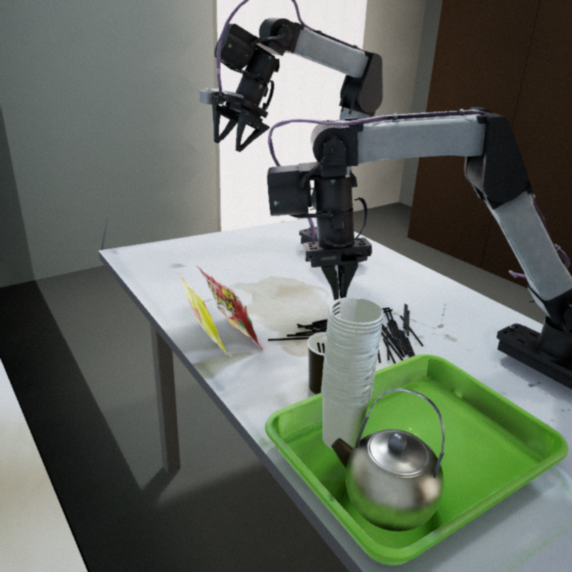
Guess how far the steel kettle near (395, 503) is from the lens. Reply in plain English.
The camera depth at the steel kettle near (395, 503) is 62 cm.
how much behind the yellow snack bag near (202, 310) is point (185, 553)
Reply in plain English.
Subtracting the depth of the yellow snack bag near (202, 310) from that of point (185, 553) gives 51 cm.
Depth reading at point (51, 430)? Reply in plain English.
From the viewpoint of this photo, point (51, 430) is 184 cm away.
Which lies at the greater depth: the red snack bag near (234, 317) or point (286, 567)? Reply in plain English.
Between the red snack bag near (234, 317) and point (286, 567), the greater distance from the camera belongs to point (286, 567).
For this photo, is point (331, 460) or point (86, 377) closer to the camera? Reply in plain English.
Comparing point (331, 460) and point (86, 377), the smaller distance from the camera belongs to point (331, 460).
